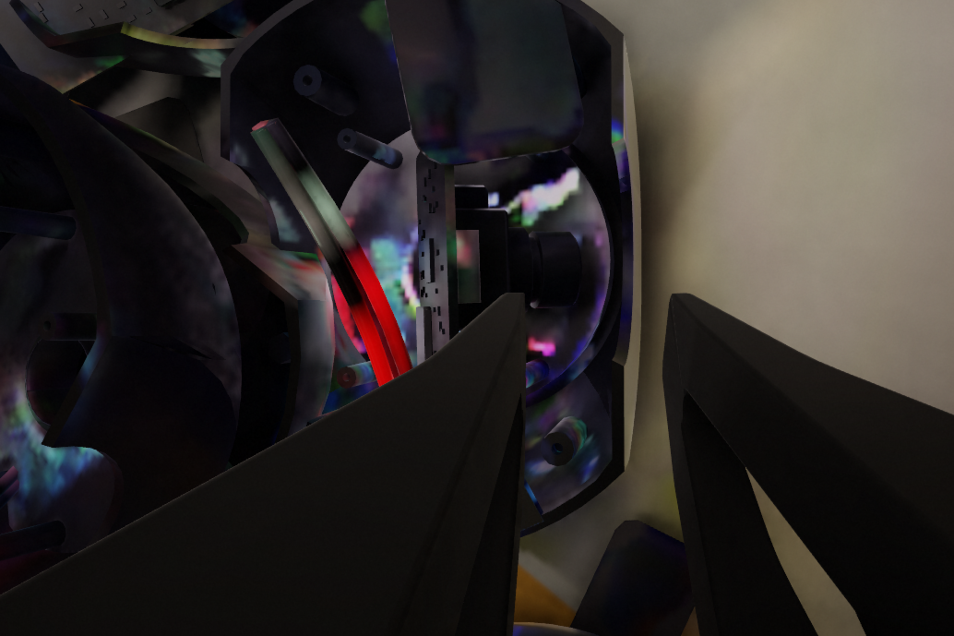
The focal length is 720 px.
need to line the fingers up with the spot at pixel 245,99, which way, left or right? Tell me briefly.

Left.

What left/right and up/down correction puts the spot at pixel 239,384 dead ahead of the jaws in m? Tell me briefly.

Jog 0.058 m left and 0.018 m down.

Question for the scene: gripper goes 0.03 m ahead in its facing direction — is the spot at pixel 245,99 still beyond it?

Yep

What's the approach distance from the fingertips to the spot at pixel 239,384 in m? Tell me briefly.

Around 0.010 m to go.

